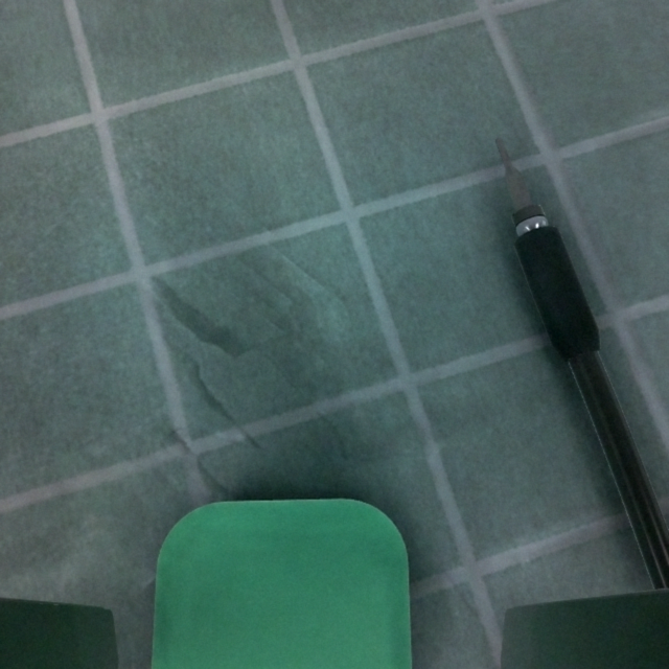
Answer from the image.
Query: Quick one: depth of the spot at pixel [393, 580], in inches? Just the number.
Result: 4.5
Query: What's the depth of the spot at pixel [302, 497] in this frame, in inches? Just the number.
Result: 5.3
Query: Please report the distance between the lens and the spot at pixel [16, 88]. Report lengths in inches. Just the number.
Result: 6.2
Query: does the spot at pixel [172, 612] exceed 7 in in distance from the camera
Result: No
